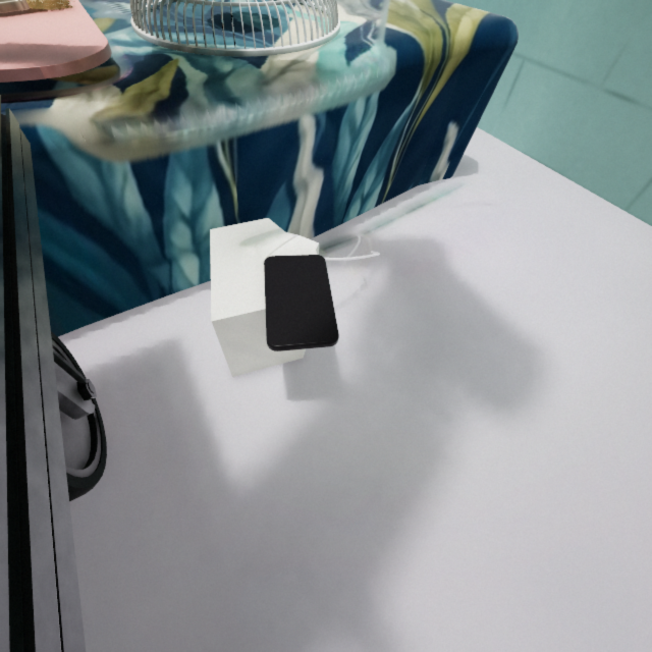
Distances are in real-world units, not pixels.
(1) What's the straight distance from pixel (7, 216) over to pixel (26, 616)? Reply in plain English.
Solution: Roughly 0.174 m.
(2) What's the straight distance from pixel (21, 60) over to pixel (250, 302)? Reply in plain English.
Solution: Roughly 0.278 m.
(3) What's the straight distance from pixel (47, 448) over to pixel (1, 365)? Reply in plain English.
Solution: Roughly 0.030 m.
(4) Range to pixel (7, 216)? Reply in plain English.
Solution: 0.169 m from the camera.
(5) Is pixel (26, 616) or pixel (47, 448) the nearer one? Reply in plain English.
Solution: Pixel (26, 616), it seems.
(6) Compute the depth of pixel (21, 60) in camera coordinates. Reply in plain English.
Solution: It's about 0.293 m away.
